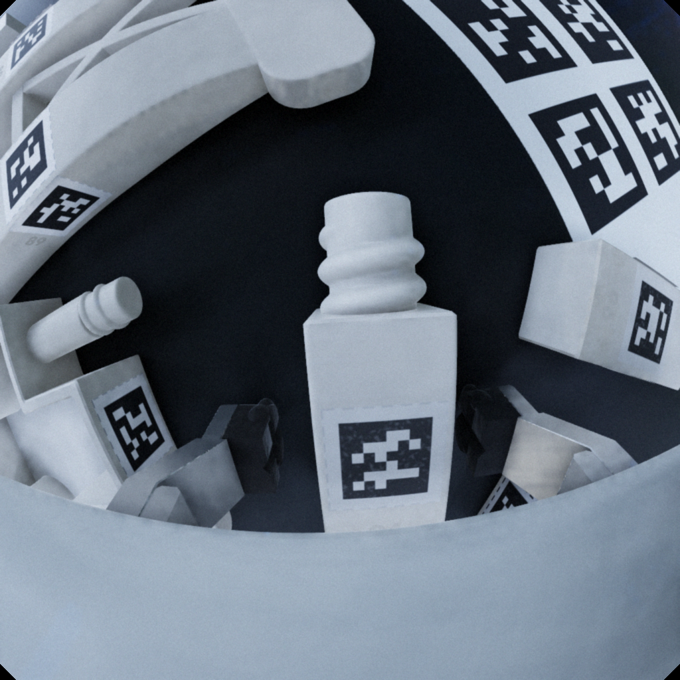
the white block @ (367,376) observed depth	6 cm
the spot at pixel (359,263) distance to camera	6 cm
depth of the spot at pixel (245,252)	9 cm
range offset the spot at pixel (392,134) behind the spot at pixel (592,325)	2 cm
the spot at pixel (515,360) depth estimate	9 cm
